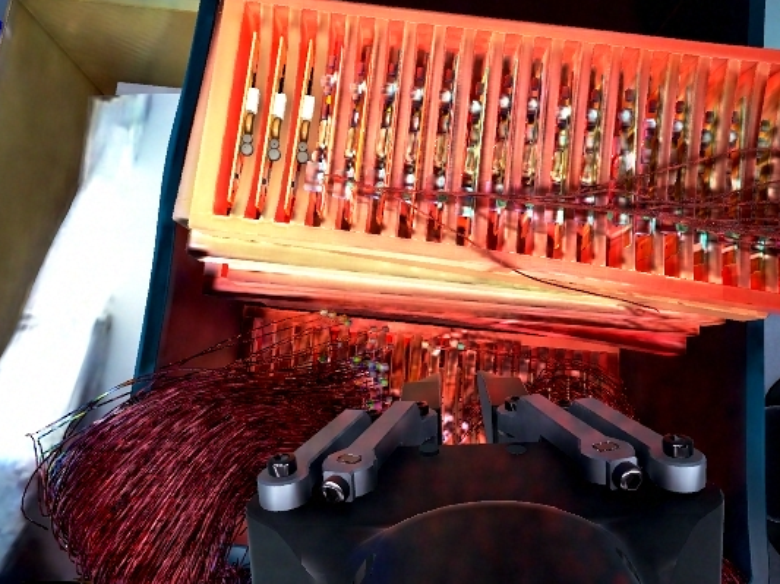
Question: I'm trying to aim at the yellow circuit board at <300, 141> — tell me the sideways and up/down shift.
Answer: left by 90 mm; up by 104 mm

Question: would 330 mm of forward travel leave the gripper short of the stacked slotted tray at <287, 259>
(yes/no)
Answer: no

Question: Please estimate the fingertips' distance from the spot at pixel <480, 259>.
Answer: 120 mm

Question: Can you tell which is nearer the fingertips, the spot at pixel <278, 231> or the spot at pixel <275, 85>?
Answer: the spot at pixel <278, 231>

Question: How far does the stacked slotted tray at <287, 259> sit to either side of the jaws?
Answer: left by 106 mm

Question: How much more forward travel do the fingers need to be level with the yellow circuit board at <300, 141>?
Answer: 139 mm

